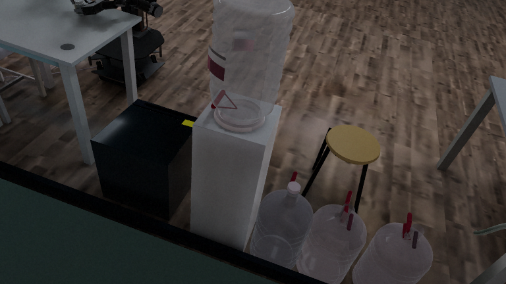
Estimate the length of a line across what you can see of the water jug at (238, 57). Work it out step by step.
True size ≈ 26.2 cm
Edge pixels: (208, 55), (283, 62)
Size in pixels = √((283 - 208)² + (62 - 55)²) = 75 px
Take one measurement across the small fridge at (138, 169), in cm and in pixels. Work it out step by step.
True size ≈ 59.0 cm
Edge pixels: (126, 205), (160, 105)
Size in pixels = √((160 - 126)² + (205 - 105)²) = 106 px
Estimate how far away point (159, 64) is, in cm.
296.4
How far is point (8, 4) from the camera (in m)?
2.094
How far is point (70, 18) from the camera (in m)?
2.073
